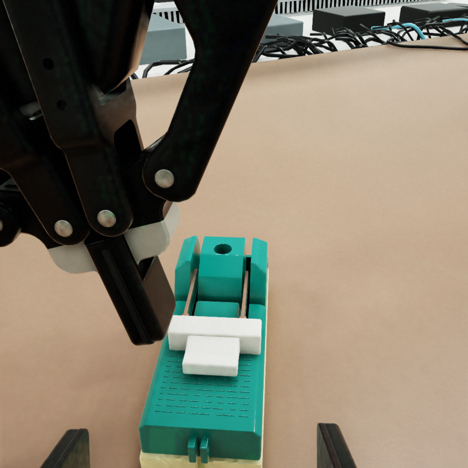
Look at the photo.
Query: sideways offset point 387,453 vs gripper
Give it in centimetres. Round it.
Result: right 7 centimetres
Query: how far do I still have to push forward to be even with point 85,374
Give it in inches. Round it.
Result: around 3 inches
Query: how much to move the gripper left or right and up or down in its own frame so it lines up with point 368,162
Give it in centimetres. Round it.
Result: right 12 centimetres, up 11 centimetres
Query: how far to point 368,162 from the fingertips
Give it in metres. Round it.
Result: around 0.33 metres
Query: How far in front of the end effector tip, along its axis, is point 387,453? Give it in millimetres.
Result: around 38 millimetres
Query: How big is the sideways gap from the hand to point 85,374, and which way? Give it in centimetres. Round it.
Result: left 6 centimetres
